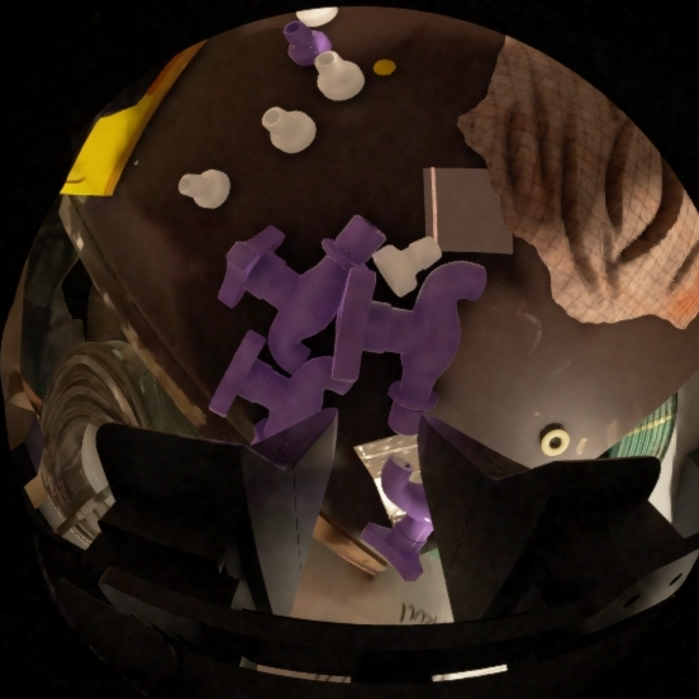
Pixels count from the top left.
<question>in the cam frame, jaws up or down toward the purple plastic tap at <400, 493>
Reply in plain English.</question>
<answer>Pointing the TCP at the purple plastic tap at <400, 493> means moving it in the image down.</answer>
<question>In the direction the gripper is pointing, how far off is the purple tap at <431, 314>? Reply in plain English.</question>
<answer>Along the tool axis, the purple tap at <431, 314> sits beyond the tool tip by 3.6 cm.</answer>
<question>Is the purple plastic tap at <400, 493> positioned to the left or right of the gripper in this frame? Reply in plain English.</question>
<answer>Compared with the jaws, the purple plastic tap at <400, 493> is off to the right.</answer>
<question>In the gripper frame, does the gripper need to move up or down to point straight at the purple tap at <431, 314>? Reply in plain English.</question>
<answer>To aim directly at the purple tap at <431, 314>, the end effector must shift, in its own frame, up.</answer>
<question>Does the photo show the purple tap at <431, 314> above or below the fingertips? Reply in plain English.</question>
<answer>In the photo, the purple tap at <431, 314> is above the fingertips.</answer>
